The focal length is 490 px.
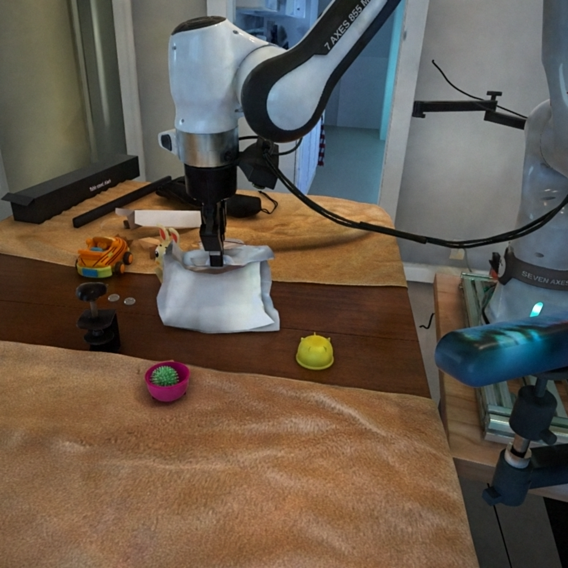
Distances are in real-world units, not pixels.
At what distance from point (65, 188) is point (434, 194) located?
1816mm

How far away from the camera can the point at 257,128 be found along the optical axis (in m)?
0.601

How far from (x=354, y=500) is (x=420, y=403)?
201mm

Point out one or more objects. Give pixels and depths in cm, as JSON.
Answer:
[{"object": "white long box", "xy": [135, 222], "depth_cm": 114.0}, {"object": "long black box", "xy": [36, 207], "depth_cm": 121.6}, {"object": "black clamp", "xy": [101, 327], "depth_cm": 71.7}, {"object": "black rod", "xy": [131, 197], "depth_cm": 139.1}, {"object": "orange toy car", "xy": [100, 259], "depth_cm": 98.2}, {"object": "black bag", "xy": [239, 207], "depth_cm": 130.9}]

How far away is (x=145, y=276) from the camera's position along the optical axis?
1.020 m

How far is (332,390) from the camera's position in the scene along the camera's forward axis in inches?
27.83

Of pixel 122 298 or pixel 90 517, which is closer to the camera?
pixel 90 517

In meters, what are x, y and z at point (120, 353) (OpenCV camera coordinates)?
(-0.260, 0.109, 0.780)

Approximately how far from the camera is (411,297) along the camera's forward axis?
2576 millimetres

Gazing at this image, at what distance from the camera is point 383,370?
76.7cm

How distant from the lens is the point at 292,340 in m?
0.831

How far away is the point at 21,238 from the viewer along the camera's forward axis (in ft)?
3.771

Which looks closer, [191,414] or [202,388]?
[191,414]

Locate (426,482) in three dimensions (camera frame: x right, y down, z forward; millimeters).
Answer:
(164, 228, 566)

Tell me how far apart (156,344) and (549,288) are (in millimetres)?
639

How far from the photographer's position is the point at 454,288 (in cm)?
112.7

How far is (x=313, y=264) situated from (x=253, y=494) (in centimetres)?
62.0

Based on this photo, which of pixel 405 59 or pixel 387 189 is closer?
pixel 405 59
